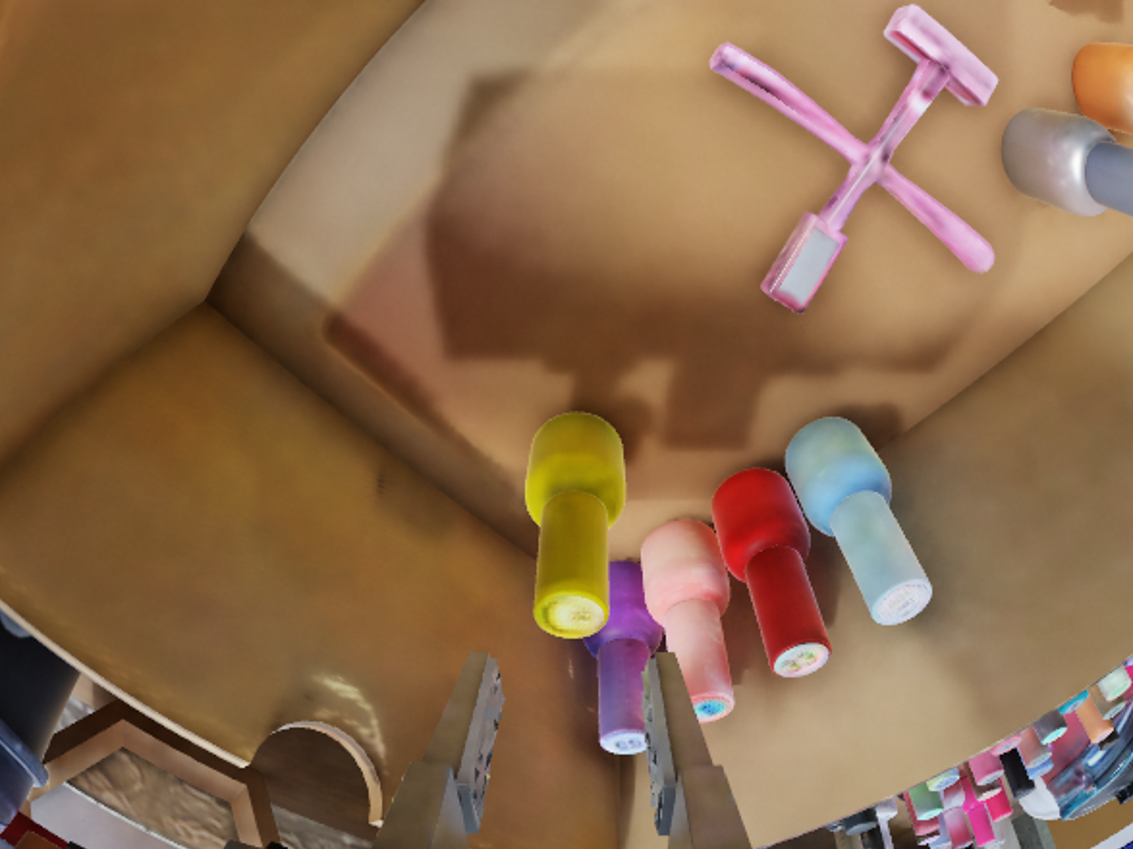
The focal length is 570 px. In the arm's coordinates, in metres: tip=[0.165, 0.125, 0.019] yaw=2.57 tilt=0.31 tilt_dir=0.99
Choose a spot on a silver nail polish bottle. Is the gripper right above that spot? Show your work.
Silver nail polish bottle: pixel (1037, 172)
Spot straight below the gripper: (573, 622)
Gap right in the picture ≈ 0.136 m
Gap up in the picture ≈ 0.115 m
Picture right, in the arm's axes = (cos(yaw), sin(yaw)) = (cos(2.57), sin(2.57)) = (-0.841, 0.541)
Picture up, in the arm's axes = (-sin(yaw), cos(yaw)) = (-0.541, -0.841)
Move = gap right × picture right + gap up × picture up = 0.136 × (-0.841, 0.541) + 0.115 × (-0.541, -0.841) = (-0.177, -0.023) m
Target = tip + move = (0.165, 0.125) + (-0.177, -0.023) = (-0.012, 0.102) m
Distance to move = √((-0.177)² + (-0.023)²) = 0.178 m
Lined up (within 0.02 m)? 0.178 ≥ 0.02, so no
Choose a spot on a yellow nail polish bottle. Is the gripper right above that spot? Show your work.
Yellow nail polish bottle: pixel (583, 462)
Spot straight below the gripper: (573, 622)
Gap right in the picture ≈ 0.002 m
Gap up in the picture ≈ 0.017 m
Picture right, in the arm's axes = (cos(yaw), sin(yaw)) = (cos(2.57), sin(2.57)) = (-0.841, 0.541)
Picture up, in the arm's axes = (-sin(yaw), cos(yaw)) = (-0.541, -0.841)
Move = gap right × picture right + gap up × picture up = 0.002 × (-0.841, 0.541) + 0.017 × (-0.541, -0.841) = (-0.011, -0.013) m
Target = tip + move = (0.165, 0.125) + (-0.011, -0.013) = (0.154, 0.112) m
Distance to move = √((-0.011)² + (-0.013)²) = 0.017 m
Lined up (within 0.02 m)? 0.017 < 0.02, so yes
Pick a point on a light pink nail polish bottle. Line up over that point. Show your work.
Light pink nail polish bottle: pixel (680, 562)
Spot straight below the gripper: (573, 622)
Gap right in the picture ≈ 0.036 m
Gap up in the picture ≈ -0.029 m, after correcting for the viewing angle (in raw pixels, the point is above the landing spot)
Picture right, in the arm's axes = (cos(yaw), sin(yaw)) = (cos(2.57), sin(2.57)) = (-0.841, 0.541)
Picture up, in the arm's axes = (-sin(yaw), cos(yaw)) = (-0.541, -0.841)
Move = gap right × picture right + gap up × picture up = 0.036 × (-0.841, 0.541) + (-0.029) × (-0.541, -0.841) = (-0.015, 0.044) m
Target = tip + move = (0.165, 0.125) + (-0.015, 0.044) = (0.150, 0.169) m
Distance to move = √((-0.015)² + 0.044²) = 0.046 m
Lined up already (within 0.02 m)? 0.046 ≥ 0.02, so no
